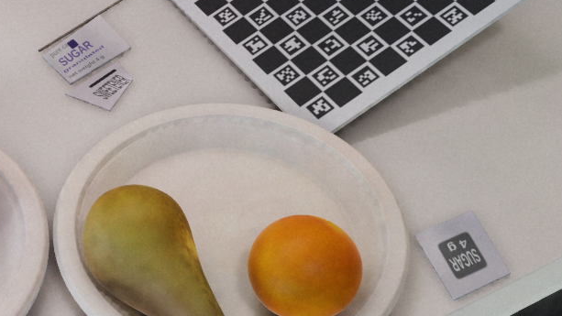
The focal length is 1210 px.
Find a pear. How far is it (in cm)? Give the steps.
Location: (143, 274)
Opposite edges: (96, 279), (194, 242)
Apparent size = √((194 − 96)² + (279 − 242)²) = 105 px
Actual size ≈ 6.2 cm
Depth = focal length × actual size / apparent size = 1210 × 6.2 / 105 = 71.4 cm
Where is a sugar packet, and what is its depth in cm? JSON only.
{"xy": [457, 255], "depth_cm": 75.7}
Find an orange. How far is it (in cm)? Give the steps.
Location: (325, 265)
Opposite edges: (247, 265), (362, 265)
Apparent size = 362 − 247 = 115 px
Actual size ≈ 6.6 cm
Depth = focal length × actual size / apparent size = 1210 × 6.6 / 115 = 69.4 cm
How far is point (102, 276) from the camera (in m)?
0.71
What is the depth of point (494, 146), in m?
0.83
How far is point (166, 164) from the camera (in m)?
0.82
